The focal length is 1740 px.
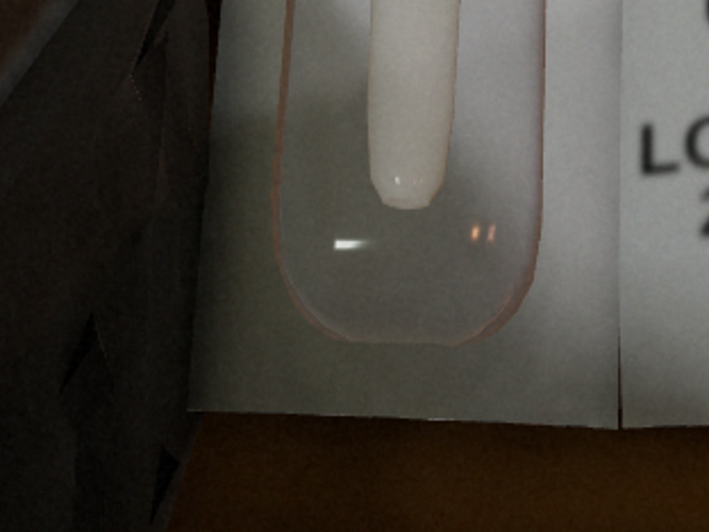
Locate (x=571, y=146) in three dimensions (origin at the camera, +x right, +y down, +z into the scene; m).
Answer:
(0.010, -0.005, 0.076)

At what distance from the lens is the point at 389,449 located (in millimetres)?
102

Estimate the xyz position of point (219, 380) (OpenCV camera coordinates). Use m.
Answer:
(-0.006, 0.005, 0.075)

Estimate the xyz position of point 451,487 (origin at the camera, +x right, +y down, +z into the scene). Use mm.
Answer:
(6, 13, 101)

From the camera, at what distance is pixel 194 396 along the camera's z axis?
0.076 meters

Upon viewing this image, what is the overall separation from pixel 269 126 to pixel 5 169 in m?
0.028

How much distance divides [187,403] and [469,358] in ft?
0.041

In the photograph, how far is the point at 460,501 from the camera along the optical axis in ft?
0.331

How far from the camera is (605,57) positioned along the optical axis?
77 mm

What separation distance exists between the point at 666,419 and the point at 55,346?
2.9cm

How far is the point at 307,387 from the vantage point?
0.075 metres

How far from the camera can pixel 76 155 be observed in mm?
56

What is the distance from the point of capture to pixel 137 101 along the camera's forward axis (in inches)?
2.48

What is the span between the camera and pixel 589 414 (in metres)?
0.074

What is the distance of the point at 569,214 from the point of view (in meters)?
0.076
